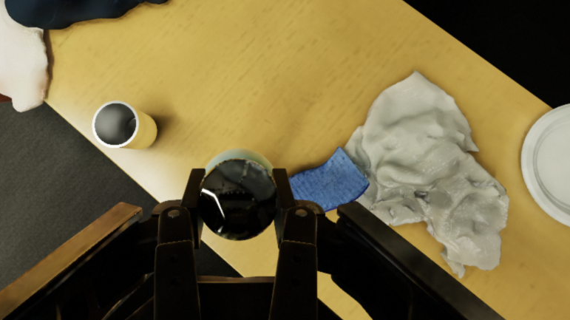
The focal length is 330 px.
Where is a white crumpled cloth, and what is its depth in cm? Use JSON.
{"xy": [424, 178], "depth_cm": 38.8}
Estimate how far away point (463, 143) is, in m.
0.42
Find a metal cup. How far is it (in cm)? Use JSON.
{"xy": [120, 123], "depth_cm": 46.1}
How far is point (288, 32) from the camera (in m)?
0.48
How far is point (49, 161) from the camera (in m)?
1.25
